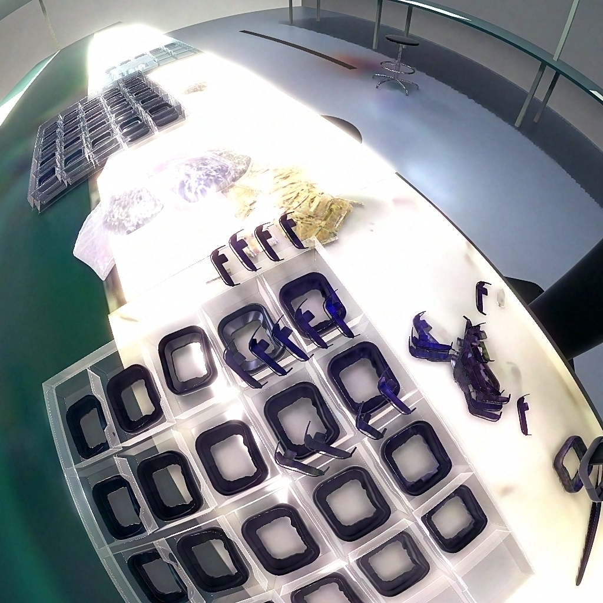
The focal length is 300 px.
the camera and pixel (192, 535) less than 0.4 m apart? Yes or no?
yes
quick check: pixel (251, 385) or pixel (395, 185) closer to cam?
pixel (251, 385)
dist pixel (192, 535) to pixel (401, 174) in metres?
1.723 m
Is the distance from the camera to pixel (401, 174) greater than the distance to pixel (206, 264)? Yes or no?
yes
